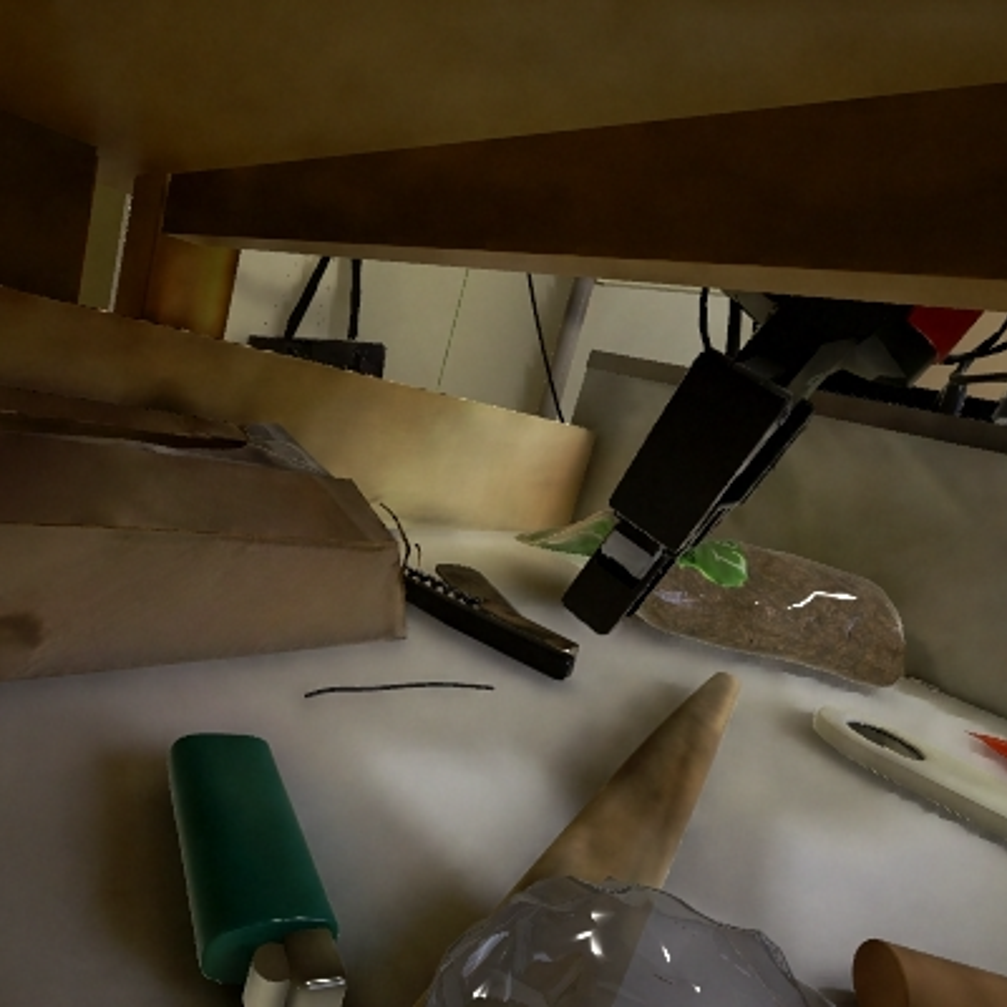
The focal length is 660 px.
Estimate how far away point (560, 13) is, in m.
0.108
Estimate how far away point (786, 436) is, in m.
0.218
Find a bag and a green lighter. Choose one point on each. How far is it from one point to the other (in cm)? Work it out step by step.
Bag: pixel (769, 587), depth ≈ 36.2 cm
Green lighter: pixel (247, 869), depth ≈ 11.9 cm
Offset in the image plane ≈ 22.0 cm
Depth offset = 36.2 - 11.9 = 24.3 cm
Total distance = sqrt(offset in the image plane^2 + depth offset^2) = sqrt(22.0^2 + 24.3^2) = 32.8 cm
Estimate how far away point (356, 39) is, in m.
0.134
